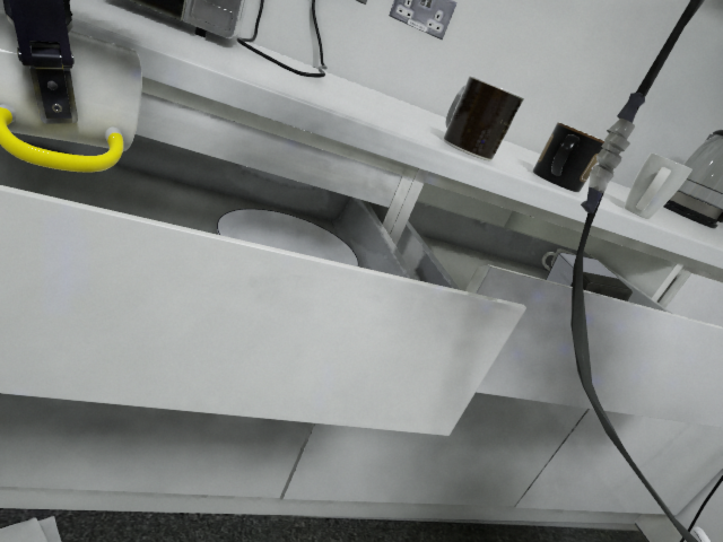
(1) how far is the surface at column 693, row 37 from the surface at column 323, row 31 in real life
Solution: 100.8 cm
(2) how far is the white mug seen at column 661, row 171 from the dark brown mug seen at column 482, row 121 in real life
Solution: 33.0 cm
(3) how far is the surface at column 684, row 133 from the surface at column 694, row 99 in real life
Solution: 9.8 cm
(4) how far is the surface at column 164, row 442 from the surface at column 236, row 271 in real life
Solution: 62.1 cm
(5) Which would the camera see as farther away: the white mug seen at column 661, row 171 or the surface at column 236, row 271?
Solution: the white mug seen at column 661, row 171
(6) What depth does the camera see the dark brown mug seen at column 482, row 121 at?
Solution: 67.1 cm
